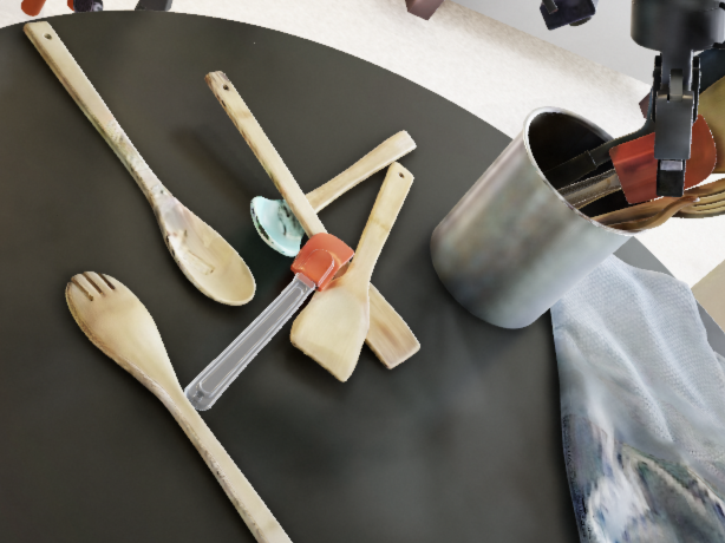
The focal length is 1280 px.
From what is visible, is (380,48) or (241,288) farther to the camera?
(380,48)

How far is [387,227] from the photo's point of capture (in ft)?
3.76

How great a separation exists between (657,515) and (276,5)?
6.027 feet

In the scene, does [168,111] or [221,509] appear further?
[168,111]

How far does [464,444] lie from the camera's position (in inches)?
41.23

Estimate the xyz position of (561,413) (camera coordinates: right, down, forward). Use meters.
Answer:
(0.176, 0.126, 1.135)

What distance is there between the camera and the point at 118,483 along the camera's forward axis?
0.84 m

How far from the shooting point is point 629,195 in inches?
44.63

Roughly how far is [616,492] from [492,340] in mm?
171

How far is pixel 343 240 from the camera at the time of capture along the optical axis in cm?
112.2

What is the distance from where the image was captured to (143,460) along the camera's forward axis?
860mm

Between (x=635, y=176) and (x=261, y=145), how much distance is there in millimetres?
330

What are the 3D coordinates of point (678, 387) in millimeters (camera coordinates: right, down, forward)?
(303, 112, 1236)

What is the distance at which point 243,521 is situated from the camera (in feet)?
2.87

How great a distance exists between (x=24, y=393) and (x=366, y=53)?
6.733 feet

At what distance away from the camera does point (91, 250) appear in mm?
950

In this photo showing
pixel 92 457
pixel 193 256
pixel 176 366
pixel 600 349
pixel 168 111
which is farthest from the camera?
pixel 600 349
